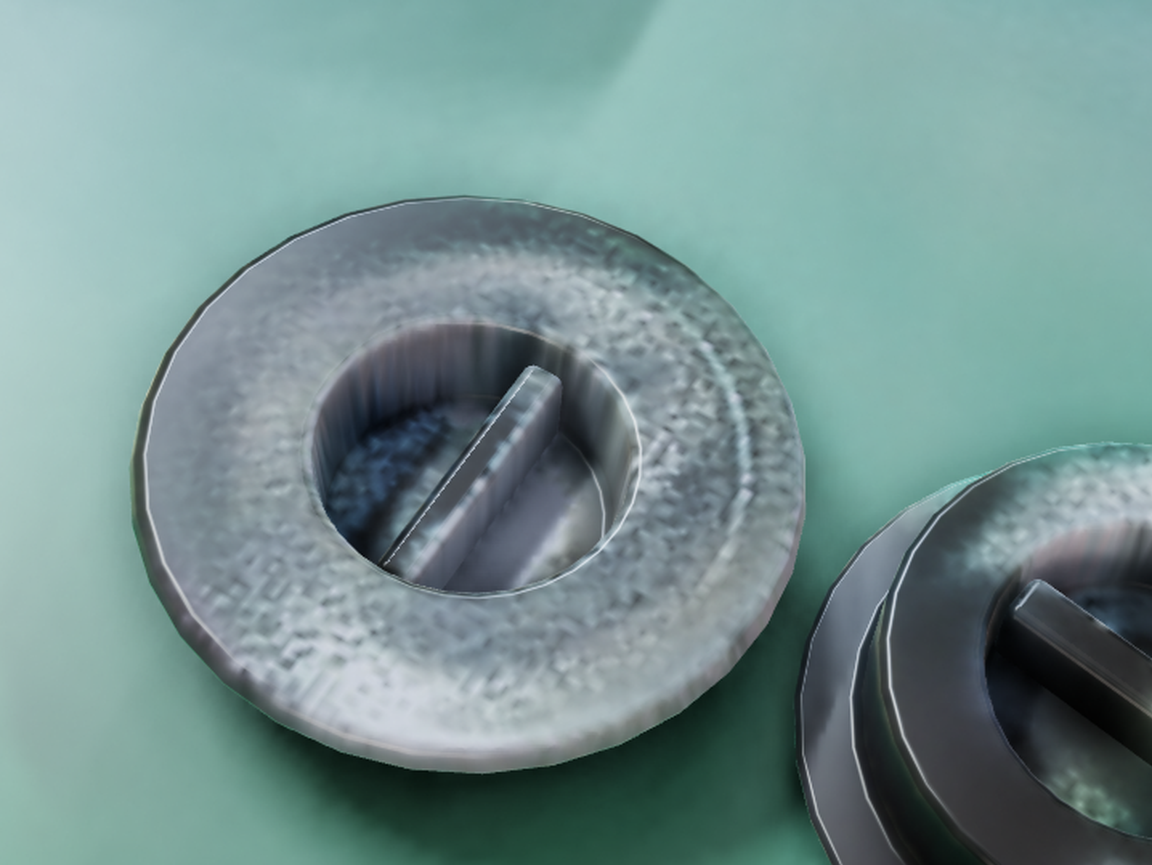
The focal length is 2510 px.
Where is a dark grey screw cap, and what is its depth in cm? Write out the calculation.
Position in the image: (475, 578)
Endpoints: (130, 483), (805, 483)
Size in pixels = 805 - 130 = 675 px
Physical size ≈ 5.8 cm
Depth = focal length * physical size / size in pixels = 2510 * 5.8 / 675 = 21.6 cm
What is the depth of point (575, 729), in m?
0.204
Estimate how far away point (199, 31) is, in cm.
26.6
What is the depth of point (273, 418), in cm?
21.9
